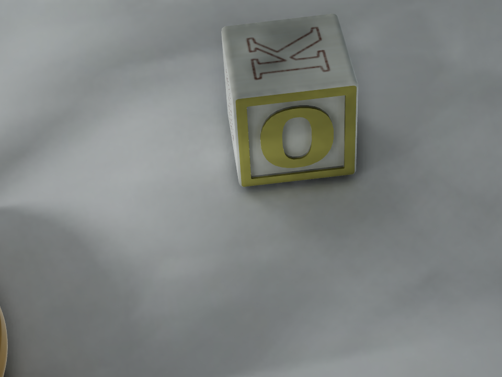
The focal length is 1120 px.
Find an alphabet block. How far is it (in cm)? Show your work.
Pixel: (290, 82)
Edges: (283, 19), (302, 180)
Size in pixels = sqrt((302 - 283)^2 + (180 - 19)^2) = 162 px
Physical size: about 4.1 cm
Depth = focal length * physical size / size in pixels = 1120 * 4.1 / 162 = 28.3 cm
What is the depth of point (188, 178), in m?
0.29
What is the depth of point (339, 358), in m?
0.25
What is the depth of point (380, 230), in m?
0.27
